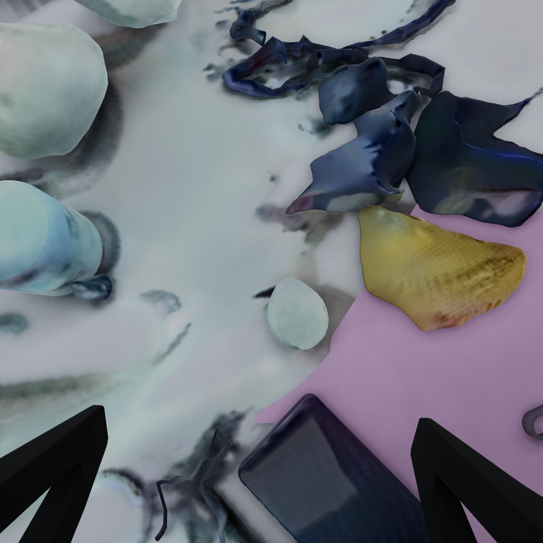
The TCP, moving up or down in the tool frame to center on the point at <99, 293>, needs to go 40 millimeters down.
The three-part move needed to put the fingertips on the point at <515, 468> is 185 millimeters to the right, 162 millimeters down and 126 millimeters forward.
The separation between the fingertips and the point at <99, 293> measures 218 millimeters.
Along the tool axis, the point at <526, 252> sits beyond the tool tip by 212 millimeters.
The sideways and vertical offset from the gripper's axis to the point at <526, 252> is 208 millimeters to the right and 20 millimeters down.
